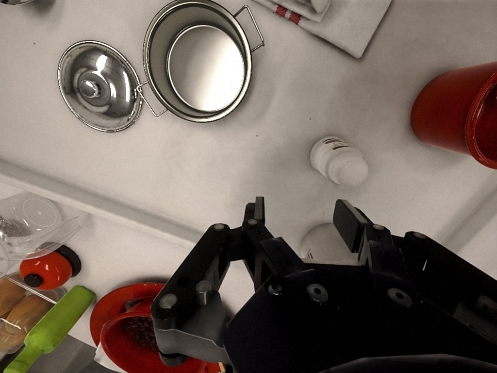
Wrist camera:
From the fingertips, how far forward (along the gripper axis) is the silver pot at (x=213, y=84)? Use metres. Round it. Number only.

0.10

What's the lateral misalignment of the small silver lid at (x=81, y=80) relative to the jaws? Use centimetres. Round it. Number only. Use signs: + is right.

-22

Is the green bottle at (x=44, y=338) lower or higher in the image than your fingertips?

Lower

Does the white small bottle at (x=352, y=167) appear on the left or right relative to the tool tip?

right

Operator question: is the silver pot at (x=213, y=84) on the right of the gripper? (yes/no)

No

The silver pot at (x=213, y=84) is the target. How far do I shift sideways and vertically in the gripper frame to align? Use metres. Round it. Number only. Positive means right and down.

(-0.08, -0.10)

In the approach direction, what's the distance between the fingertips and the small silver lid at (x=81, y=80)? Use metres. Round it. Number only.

0.09

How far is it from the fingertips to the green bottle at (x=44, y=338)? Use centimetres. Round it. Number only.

38

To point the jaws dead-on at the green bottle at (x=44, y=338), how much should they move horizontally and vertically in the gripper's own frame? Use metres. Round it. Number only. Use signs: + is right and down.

(-0.31, 0.22)

